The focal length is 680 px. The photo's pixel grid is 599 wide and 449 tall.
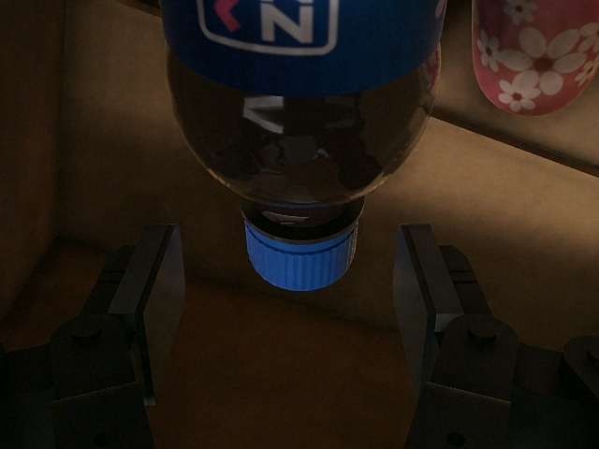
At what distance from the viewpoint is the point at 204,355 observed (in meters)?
0.222

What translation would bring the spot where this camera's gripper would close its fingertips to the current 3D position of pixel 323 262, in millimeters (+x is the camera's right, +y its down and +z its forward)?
(9, 0, 15)

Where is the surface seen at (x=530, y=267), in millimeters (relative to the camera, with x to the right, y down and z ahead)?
(74, 14, 216)

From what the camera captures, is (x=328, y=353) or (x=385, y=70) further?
(x=328, y=353)

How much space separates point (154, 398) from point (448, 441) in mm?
64

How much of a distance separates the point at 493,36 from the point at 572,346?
0.065 metres

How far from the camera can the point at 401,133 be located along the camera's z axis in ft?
0.429

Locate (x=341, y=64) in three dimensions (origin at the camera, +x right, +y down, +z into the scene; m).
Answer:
(0.007, -0.027, 0.114)

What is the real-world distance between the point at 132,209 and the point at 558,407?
15.4 cm

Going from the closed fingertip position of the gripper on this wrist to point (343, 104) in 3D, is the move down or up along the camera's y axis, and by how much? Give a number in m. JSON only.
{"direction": "up", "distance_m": 0.031}

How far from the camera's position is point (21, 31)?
0.497ft

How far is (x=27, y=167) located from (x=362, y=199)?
0.093 meters

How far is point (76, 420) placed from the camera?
90mm

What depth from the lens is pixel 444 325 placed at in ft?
0.402

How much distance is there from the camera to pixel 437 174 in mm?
194

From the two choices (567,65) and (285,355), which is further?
(285,355)

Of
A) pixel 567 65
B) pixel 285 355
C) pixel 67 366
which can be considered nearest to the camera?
pixel 67 366

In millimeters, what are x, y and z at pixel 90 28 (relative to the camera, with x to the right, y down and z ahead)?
(-55, -51, 177)

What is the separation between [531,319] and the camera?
23.4 centimetres

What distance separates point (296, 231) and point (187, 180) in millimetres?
61

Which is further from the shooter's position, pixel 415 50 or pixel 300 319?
pixel 300 319

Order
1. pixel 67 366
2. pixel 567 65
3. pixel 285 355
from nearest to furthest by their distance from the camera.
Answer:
pixel 67 366
pixel 567 65
pixel 285 355

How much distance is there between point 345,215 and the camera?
0.546ft

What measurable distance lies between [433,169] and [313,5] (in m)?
0.097

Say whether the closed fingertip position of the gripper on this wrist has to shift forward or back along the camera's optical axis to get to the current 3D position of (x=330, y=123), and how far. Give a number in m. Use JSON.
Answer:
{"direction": "back", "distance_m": 0.034}

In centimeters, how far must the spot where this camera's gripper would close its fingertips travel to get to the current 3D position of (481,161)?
6.8

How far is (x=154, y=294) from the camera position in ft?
0.429
